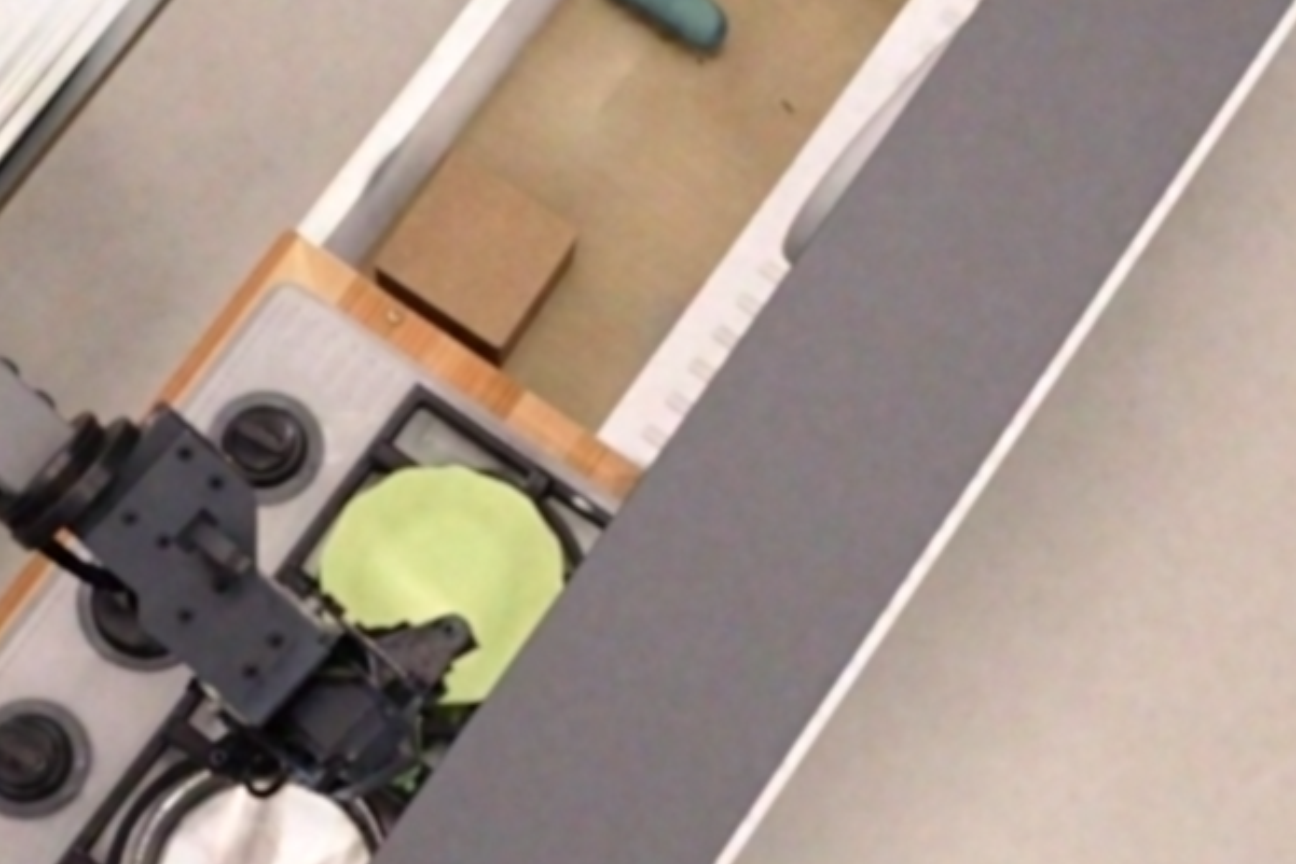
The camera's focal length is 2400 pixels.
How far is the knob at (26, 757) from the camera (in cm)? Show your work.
Actual span ≈ 3.6 cm
Opposite edges: (26, 713), (26, 803)
Span in pixels = 803 - 713 = 90 px
Distance = focal length · actual span / span in pixels = 2400 · 3.6 / 90 = 96.0 cm
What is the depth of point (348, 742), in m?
0.744
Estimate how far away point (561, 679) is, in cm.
46.7
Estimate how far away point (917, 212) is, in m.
0.493
